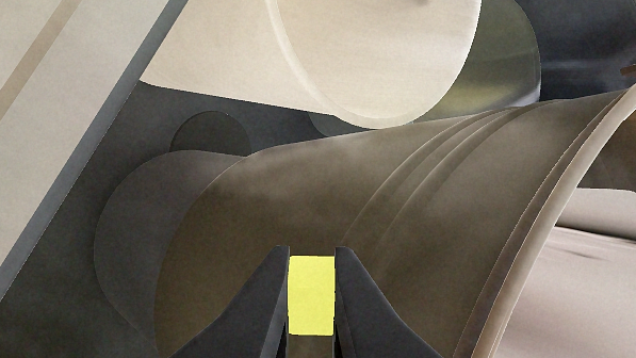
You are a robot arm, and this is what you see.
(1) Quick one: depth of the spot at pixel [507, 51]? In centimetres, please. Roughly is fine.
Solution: Close to 56 centimetres.
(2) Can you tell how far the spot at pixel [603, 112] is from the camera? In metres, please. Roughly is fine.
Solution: That's 0.18 metres.
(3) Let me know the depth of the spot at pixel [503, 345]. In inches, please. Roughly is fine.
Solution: 10 inches from the camera.
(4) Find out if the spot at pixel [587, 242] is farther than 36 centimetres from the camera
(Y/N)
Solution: N.
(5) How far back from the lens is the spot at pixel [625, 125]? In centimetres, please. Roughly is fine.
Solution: It's roughly 29 centimetres from the lens.
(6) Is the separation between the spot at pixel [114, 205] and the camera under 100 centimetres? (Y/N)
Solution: Y.
